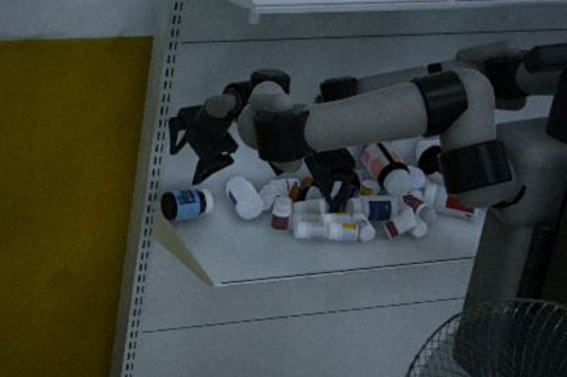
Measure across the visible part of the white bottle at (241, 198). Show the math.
Real size ≈ 4.8 cm
Opposite edges: (233, 204), (254, 190)
Apparent size = sqrt((254 - 233)^2 + (204 - 190)^2) = 25 px
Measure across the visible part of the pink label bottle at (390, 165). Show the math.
Real size ≈ 6.3 cm
Opposite edges: (373, 178), (401, 158)
Apparent size = sqrt((401 - 373)^2 + (178 - 158)^2) = 34 px
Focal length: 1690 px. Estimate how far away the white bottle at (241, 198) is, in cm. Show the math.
Depth = focal length * real size / apparent size = 1690 * 4.8 / 25 = 324.5 cm
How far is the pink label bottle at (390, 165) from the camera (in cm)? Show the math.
Depth = focal length * real size / apparent size = 1690 * 6.3 / 34 = 313.1 cm
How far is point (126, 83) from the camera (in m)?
3.004
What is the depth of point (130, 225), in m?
3.133
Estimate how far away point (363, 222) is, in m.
3.033
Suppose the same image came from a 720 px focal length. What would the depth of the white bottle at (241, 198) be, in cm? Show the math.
Depth = focal length * real size / apparent size = 720 * 4.8 / 25 = 138.2 cm
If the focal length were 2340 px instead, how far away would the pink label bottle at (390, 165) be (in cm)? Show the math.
Depth = focal length * real size / apparent size = 2340 * 6.3 / 34 = 433.6 cm
